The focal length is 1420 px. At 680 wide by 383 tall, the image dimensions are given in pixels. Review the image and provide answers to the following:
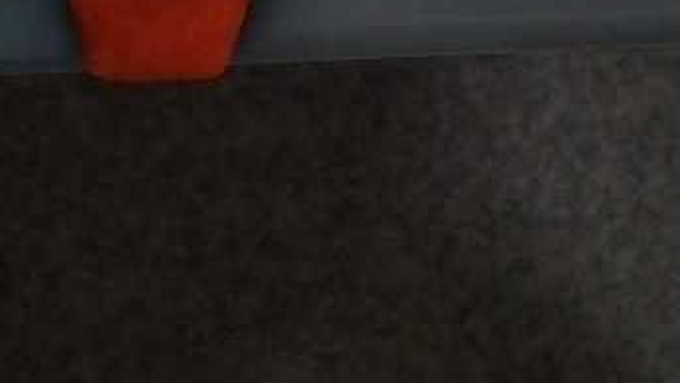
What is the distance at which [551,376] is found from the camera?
3.003 ft

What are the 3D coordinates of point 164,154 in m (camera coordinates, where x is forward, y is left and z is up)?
(0.830, 0.103, 0.022)

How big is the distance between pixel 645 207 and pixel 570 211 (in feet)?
0.169

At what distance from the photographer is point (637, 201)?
92.6 cm

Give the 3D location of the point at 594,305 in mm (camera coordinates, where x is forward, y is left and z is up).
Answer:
(921, -160, -71)

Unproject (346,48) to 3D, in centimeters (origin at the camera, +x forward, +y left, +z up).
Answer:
(39.8, -0.2, 4.0)

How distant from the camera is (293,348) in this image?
2.830ft

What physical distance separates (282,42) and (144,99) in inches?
17.56

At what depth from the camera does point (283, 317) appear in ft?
2.819

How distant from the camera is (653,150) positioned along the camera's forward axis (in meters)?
0.927

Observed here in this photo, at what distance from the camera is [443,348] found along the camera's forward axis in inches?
35.11

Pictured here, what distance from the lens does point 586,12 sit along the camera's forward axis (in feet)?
1.358

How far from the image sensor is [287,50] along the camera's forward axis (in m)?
0.392

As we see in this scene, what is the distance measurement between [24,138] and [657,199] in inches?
15.91

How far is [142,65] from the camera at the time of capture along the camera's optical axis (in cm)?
36.7

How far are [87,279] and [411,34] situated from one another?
1.519ft
